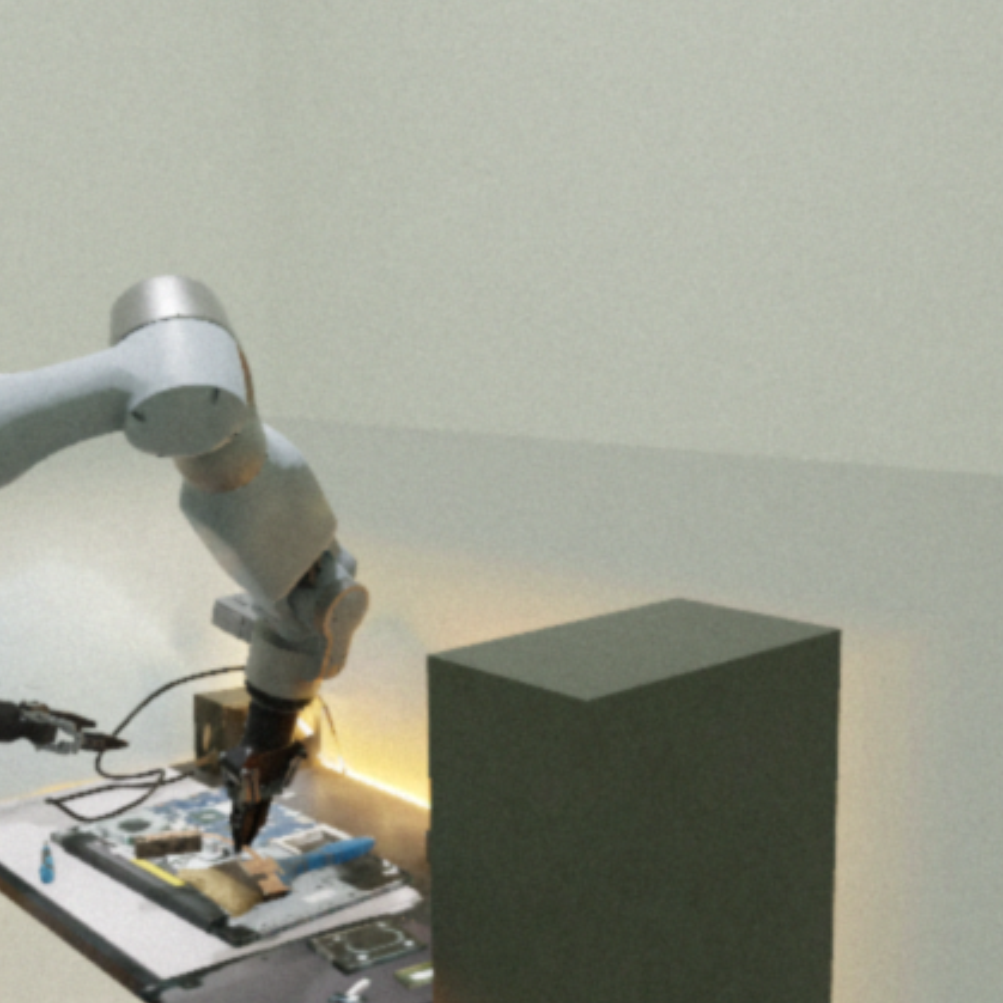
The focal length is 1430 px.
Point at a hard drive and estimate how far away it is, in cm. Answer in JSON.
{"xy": [367, 941], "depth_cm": 133.9}
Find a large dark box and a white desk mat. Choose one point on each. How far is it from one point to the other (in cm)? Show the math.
Large dark box: pixel (554, 946), depth ≈ 101.2 cm
White desk mat: pixel (92, 901), depth ≈ 147.2 cm
Offset in the image plane ≈ 42.0 cm
Depth offset = 147.2 - 101.2 = 46.0 cm
Straight-line distance = sqrt(offset in the image plane^2 + depth offset^2) = sqrt(42.0^2 + 46.0^2) = 62.3 cm
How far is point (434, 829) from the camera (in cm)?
111.1
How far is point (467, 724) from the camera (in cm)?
106.4
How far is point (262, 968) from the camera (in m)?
1.30
